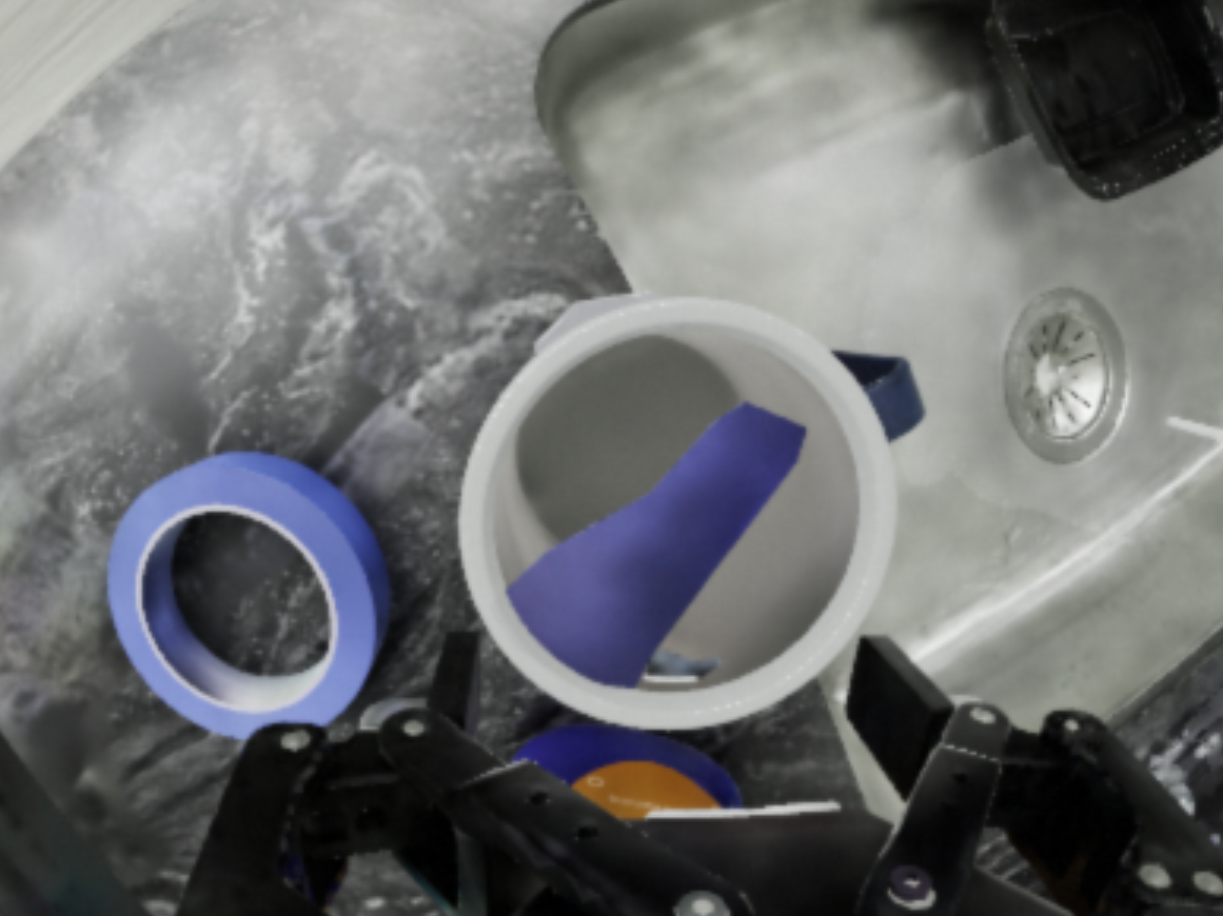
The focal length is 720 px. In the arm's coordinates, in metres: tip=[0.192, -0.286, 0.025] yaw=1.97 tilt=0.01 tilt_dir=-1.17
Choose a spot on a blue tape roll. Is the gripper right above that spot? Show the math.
Blue tape roll: at (339, 573)
Going straight down, the gripper lands at: (629, 549)
Error right in the image ≈ -0.097 m
Error up in the image ≈ -0.004 m
Image right, in the arm's axes = (cos(yaw), sin(yaw)) = (cos(1.97), sin(1.97)) = (-0.389, 0.921)
Image up, in the arm's axes = (-sin(yaw), cos(yaw)) = (-0.921, -0.389)
Move = error right × image right + error up × image up = -0.097 × (-0.389, 0.921) + (-0.004) × (-0.921, -0.389) = (0.041, -0.088) m
New position = tip + move = (0.192, -0.286) + (0.041, -0.088) = (0.233, -0.374) m
Length of the move = √(0.041² + (-0.088)²) = 0.097 m
Lined up (within 0.02 m)? 0.097 ≥ 0.02, so no
